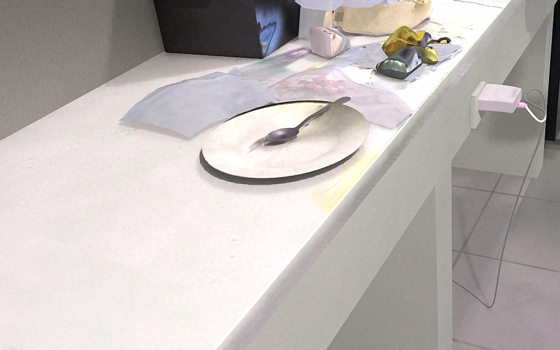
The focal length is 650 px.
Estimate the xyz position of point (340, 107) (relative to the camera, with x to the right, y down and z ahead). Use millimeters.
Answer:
(100, -112, 1076)

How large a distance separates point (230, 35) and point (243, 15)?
0.198 feet

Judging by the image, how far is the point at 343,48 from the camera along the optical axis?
1.361m

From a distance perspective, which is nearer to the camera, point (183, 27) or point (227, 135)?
point (227, 135)

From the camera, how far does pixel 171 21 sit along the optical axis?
4.820 feet

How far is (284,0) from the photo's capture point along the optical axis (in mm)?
1428

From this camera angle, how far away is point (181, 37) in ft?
4.849

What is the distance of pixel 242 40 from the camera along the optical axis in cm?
139.6

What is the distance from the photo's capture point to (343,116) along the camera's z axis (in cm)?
105.1

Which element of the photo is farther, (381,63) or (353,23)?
(353,23)

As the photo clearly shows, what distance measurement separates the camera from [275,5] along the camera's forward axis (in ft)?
4.603

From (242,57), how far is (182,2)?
17.9cm

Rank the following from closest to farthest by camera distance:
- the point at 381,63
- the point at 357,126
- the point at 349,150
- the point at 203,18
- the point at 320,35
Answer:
the point at 349,150, the point at 357,126, the point at 381,63, the point at 320,35, the point at 203,18

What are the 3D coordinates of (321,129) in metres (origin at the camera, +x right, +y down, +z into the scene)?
(0.066, -0.073, 1.048)

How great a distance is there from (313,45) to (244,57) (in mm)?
157

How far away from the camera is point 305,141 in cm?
101.8

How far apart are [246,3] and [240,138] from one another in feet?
1.351
